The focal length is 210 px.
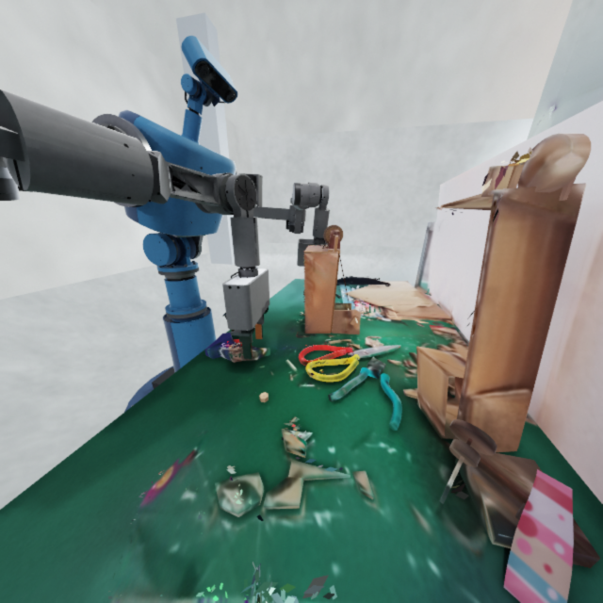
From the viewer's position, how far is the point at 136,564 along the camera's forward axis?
7.18 inches

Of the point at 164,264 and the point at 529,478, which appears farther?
the point at 164,264

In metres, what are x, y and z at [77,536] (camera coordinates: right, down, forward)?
(-0.212, 0.223, 0.198)

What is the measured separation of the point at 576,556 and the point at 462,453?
0.317 ft

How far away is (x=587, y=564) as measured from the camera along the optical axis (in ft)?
0.60

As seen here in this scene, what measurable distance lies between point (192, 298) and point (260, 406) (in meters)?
0.54

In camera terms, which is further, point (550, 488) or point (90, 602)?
point (550, 488)

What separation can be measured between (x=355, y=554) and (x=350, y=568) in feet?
0.04

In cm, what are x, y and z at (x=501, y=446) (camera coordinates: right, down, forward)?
(26.0, 18.8, 27.2)

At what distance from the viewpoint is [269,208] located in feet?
3.03

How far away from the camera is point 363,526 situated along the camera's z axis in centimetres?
20.7

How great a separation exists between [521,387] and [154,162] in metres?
0.51

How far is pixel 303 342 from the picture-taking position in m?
0.52

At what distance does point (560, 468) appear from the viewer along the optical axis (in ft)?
0.84

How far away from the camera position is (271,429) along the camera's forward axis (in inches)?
11.91

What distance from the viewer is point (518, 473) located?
0.750 feet

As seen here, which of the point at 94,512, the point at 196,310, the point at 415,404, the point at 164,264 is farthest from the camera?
the point at 196,310
